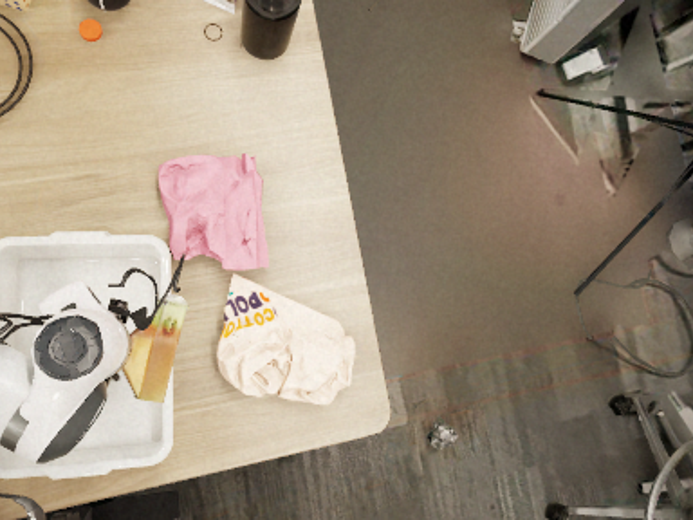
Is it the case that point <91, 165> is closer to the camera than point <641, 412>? Yes
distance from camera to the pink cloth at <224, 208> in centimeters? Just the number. 110.6
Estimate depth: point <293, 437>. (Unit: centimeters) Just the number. 112.4
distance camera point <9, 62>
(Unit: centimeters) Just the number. 111.0
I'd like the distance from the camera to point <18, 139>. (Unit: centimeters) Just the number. 109.6
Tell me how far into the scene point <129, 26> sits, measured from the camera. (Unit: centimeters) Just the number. 116.3
